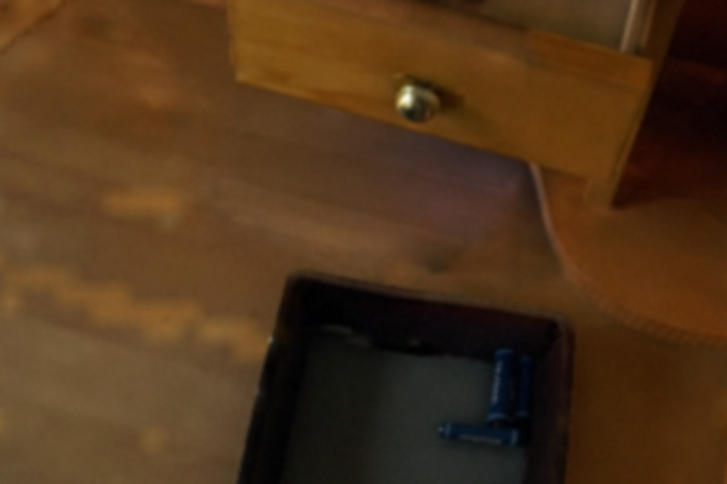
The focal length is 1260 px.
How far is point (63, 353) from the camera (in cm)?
75.5
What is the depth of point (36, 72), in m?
0.867
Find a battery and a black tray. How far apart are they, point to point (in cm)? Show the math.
Battery: pixel (507, 393), depth ≈ 73.6 cm
Black tray: pixel (342, 458), depth ≈ 72.6 cm
Offset in the image plane ≈ 10.3 cm
Depth offset = 73.6 - 72.6 = 1.0 cm
Distance = √(offset in the image plane² + depth offset²) = √(10.3² + 1.0²) = 10.3 cm
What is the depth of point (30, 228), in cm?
80.0
